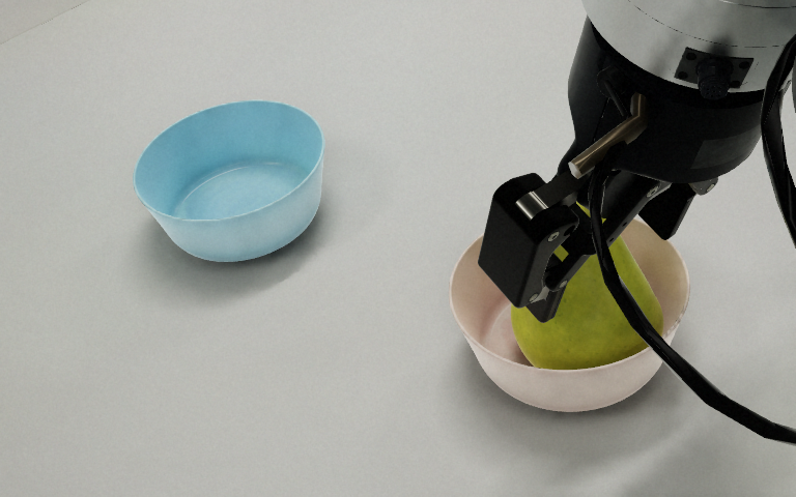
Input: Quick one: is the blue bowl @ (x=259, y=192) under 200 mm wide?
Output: yes
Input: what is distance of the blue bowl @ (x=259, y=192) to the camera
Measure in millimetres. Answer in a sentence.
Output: In camera coordinates, the blue bowl @ (x=259, y=192) has a depth of 727 mm.
